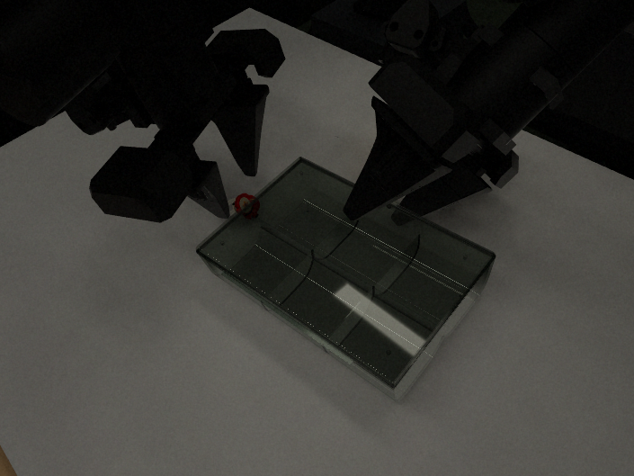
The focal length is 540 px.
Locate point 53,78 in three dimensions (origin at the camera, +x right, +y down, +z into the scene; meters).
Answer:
(-0.134, -0.081, 0.276)

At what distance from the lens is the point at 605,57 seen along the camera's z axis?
876 mm

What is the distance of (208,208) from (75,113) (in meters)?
0.117

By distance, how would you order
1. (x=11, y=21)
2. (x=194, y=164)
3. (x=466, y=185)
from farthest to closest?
1. (x=466, y=185)
2. (x=194, y=164)
3. (x=11, y=21)

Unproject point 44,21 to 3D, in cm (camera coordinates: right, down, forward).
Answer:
(-13.6, -10.8, 27.1)

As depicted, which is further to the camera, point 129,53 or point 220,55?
point 220,55

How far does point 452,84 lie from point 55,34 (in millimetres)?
232

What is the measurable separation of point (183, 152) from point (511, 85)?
21.5 cm

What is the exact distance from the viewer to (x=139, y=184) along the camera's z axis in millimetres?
334

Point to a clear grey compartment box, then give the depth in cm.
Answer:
(389, 271), 37.0 cm

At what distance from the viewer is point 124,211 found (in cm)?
35.6

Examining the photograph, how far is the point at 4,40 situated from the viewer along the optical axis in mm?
260

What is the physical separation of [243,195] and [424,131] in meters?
0.218

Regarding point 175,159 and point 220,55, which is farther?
point 220,55

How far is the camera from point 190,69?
35.2cm

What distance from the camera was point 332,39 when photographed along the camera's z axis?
700 millimetres

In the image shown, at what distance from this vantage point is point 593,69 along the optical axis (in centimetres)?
85.9

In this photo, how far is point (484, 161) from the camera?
429 mm
